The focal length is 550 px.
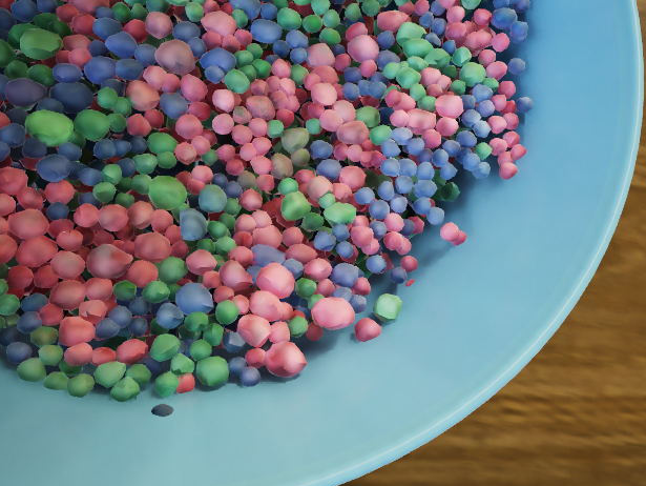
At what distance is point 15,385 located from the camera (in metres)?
0.09

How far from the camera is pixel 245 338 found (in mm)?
101

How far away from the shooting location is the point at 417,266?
12.2 centimetres

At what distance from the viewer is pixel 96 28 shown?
112mm

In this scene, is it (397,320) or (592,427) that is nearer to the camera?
(397,320)

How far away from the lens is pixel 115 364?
0.09 m

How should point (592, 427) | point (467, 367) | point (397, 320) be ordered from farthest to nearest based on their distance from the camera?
point (592, 427)
point (397, 320)
point (467, 367)

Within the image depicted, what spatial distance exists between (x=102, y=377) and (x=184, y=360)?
13 mm

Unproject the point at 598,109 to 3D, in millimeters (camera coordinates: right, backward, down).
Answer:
(55, -108, -27)

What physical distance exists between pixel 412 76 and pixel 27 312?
87 millimetres

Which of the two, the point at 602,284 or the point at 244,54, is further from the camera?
the point at 602,284

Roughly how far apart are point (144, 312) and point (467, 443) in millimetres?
96

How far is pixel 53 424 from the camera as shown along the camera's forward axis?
81mm

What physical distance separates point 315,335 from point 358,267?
24 mm

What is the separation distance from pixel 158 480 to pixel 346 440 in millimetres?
26

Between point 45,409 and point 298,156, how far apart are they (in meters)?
0.07

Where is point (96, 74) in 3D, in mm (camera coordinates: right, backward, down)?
(-44, -109, -33)

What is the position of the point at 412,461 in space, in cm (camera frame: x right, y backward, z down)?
(2.4, -14.3, 5.8)

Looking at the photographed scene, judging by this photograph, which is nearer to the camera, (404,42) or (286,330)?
(286,330)

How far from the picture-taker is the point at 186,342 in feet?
0.35

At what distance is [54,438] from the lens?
0.08 metres

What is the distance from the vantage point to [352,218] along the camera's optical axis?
0.372 feet

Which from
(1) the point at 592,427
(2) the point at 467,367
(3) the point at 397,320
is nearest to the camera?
(2) the point at 467,367
